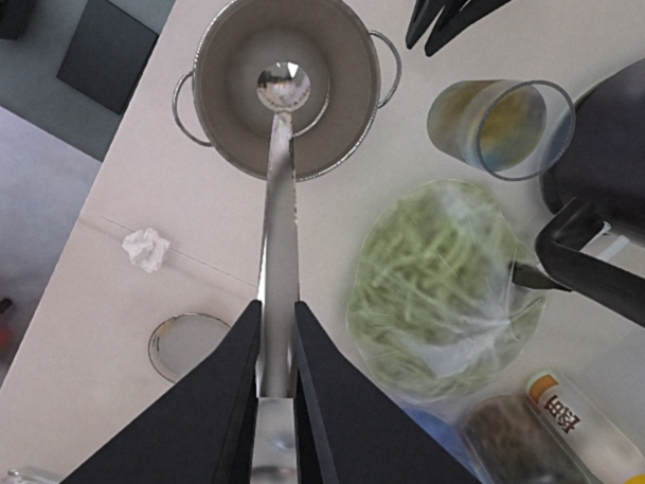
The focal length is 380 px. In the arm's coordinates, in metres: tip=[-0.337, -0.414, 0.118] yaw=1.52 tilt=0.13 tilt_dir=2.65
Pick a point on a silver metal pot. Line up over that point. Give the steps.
Silver metal pot: pixel (328, 131)
Spot straight below the gripper: (267, 177)
Offset right in the image ≈ 0.051 m
Offset up in the image ≈ 0.025 m
Image right, in the arm's axes = (cos(yaw), sin(yaw)) = (cos(1.52), sin(1.52)) = (0.051, 0.999)
Image up, in the arm's axes = (-sin(yaw), cos(yaw)) = (-0.999, 0.051)
Move = offset right · image right + offset up · image up = 0.051 · (0.051, 0.999) + 0.025 · (-0.999, 0.051) = (-0.022, 0.052) m
New position = tip + move = (-0.337, -0.414) + (-0.022, 0.052) = (-0.359, -0.362) m
Distance to move = √((-0.022)² + 0.052²) = 0.056 m
Lined up to begin with (within 0.02 m)? 0.056 ≥ 0.02, so no
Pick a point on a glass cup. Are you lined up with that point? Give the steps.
Glass cup: pixel (486, 130)
Spot straight below the gripper: (267, 177)
Offset right in the image ≈ 0.164 m
Offset up in the image ≈ 0.032 m
Image right, in the arm's axes = (cos(yaw), sin(yaw)) = (cos(1.52), sin(1.52)) = (0.051, 0.999)
Image up, in the arm's axes = (-sin(yaw), cos(yaw)) = (-0.999, 0.051)
Move = offset right · image right + offset up · image up = 0.164 · (0.051, 0.999) + 0.032 · (-0.999, 0.051) = (-0.024, 0.165) m
New position = tip + move = (-0.337, -0.414) + (-0.024, 0.165) = (-0.361, -0.249) m
Distance to move = √((-0.024)² + 0.165²) = 0.167 m
Lined up (within 0.02 m)? 0.167 ≥ 0.02, so no
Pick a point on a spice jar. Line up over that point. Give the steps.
Spice jar: pixel (509, 434)
Spot straight below the gripper: (267, 177)
Offset right in the image ≈ 0.275 m
Offset up in the image ≈ -0.298 m
Image right, in the arm's axes = (cos(yaw), sin(yaw)) = (cos(1.52), sin(1.52)) = (0.051, 0.999)
Image up, in the arm's axes = (-sin(yaw), cos(yaw)) = (-0.999, 0.051)
Move = offset right · image right + offset up · image up = 0.275 · (0.051, 0.999) + (-0.298) · (-0.999, 0.051) = (0.312, 0.260) m
New position = tip + move = (-0.337, -0.414) + (0.312, 0.260) = (-0.025, -0.154) m
Distance to move = √(0.312² + 0.260²) = 0.406 m
Lined up to begin with (within 0.02 m)? 0.406 ≥ 0.02, so no
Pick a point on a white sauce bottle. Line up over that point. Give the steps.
White sauce bottle: pixel (602, 438)
Spot straight below the gripper: (267, 177)
Offset right in the image ≈ 0.335 m
Offset up in the image ≈ -0.259 m
Image right, in the arm's axes = (cos(yaw), sin(yaw)) = (cos(1.52), sin(1.52)) = (0.051, 0.999)
Image up, in the arm's axes = (-sin(yaw), cos(yaw)) = (-0.999, 0.051)
Move = offset right · image right + offset up · image up = 0.335 · (0.051, 0.999) + (-0.259) · (-0.999, 0.051) = (0.276, 0.321) m
New position = tip + move = (-0.337, -0.414) + (0.276, 0.321) = (-0.061, -0.093) m
Distance to move = √(0.276² + 0.321²) = 0.423 m
Lined up to begin with (within 0.02 m)? 0.423 ≥ 0.02, so no
